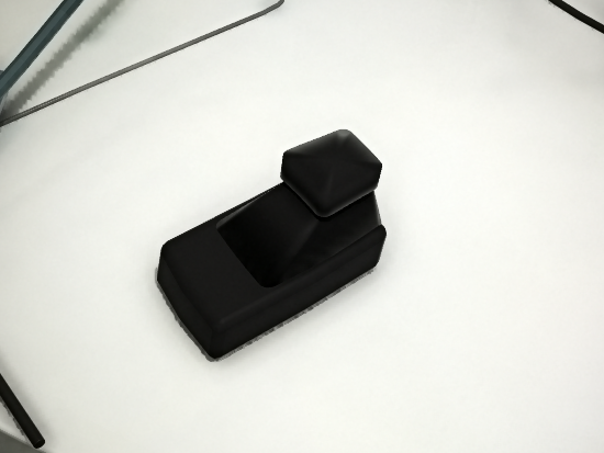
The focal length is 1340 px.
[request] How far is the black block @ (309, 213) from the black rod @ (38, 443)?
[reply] Best guess: 17.2cm.
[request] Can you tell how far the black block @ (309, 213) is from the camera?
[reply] About 67.0cm from the camera.
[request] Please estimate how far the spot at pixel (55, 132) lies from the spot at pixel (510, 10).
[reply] Straight line: 29.3cm.
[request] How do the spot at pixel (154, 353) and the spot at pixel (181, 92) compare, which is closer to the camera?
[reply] The nearer one is the spot at pixel (154, 353).
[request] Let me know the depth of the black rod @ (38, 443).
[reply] Roughly 62.0cm from the viewpoint.
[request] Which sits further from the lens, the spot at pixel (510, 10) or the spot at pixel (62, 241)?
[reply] The farther one is the spot at pixel (510, 10).
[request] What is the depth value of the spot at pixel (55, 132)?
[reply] Its depth is about 75.7cm.
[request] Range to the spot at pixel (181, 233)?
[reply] Its depth is about 71.2cm.
